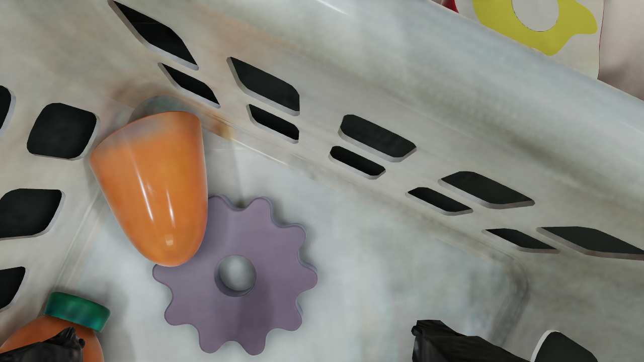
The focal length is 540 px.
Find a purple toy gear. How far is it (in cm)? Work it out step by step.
Pixel: (209, 305)
Edge pixels: (198, 332), (284, 224)
Size in the image = √((284 − 198)² + (332 − 224)²) = 138 px
True size ≈ 4.4 cm
Depth = focal length × true size / size in the image = 540 × 4.4 / 138 = 17.2 cm
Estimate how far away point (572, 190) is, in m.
0.082
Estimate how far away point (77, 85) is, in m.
0.145
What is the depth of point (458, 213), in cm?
15.5
